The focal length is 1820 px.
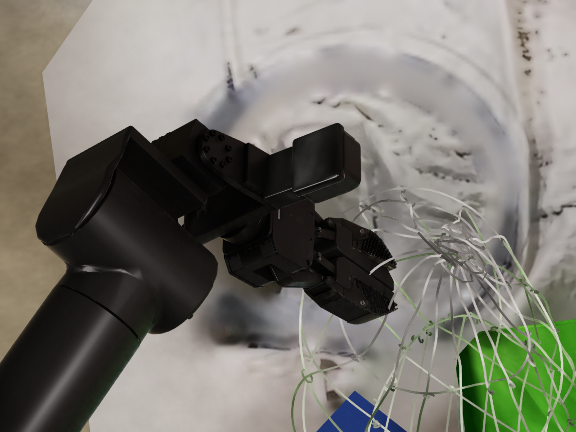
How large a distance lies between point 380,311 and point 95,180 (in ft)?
1.063

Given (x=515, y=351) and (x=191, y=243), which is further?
(x=515, y=351)

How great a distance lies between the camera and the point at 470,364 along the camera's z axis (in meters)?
1.843

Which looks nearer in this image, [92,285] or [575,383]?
[92,285]

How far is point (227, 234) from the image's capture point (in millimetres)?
1421

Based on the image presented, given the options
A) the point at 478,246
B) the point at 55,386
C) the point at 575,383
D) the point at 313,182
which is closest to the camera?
the point at 55,386

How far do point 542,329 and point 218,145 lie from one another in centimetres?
61.3

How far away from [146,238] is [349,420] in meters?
0.857

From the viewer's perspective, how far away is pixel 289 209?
4.708 ft

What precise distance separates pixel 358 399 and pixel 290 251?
71.7 cm

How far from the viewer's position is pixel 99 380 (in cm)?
127.2

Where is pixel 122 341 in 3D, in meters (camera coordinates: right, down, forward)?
(-0.117, 0.088, 1.279)

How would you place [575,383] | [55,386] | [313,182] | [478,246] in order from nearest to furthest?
[55,386], [313,182], [478,246], [575,383]

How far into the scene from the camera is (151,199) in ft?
4.299

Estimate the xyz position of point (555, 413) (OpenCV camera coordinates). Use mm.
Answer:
(267, 197, 1812)

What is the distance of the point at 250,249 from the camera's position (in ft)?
4.665

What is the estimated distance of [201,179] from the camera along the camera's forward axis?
1.349 meters

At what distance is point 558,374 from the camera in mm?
1832

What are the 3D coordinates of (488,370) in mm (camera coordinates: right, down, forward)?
(203, 156, 1839)

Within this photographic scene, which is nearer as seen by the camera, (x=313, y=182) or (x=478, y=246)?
(x=313, y=182)

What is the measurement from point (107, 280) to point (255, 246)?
17.3 centimetres

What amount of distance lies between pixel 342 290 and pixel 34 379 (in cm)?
31.8

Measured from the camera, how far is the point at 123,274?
4.208 feet
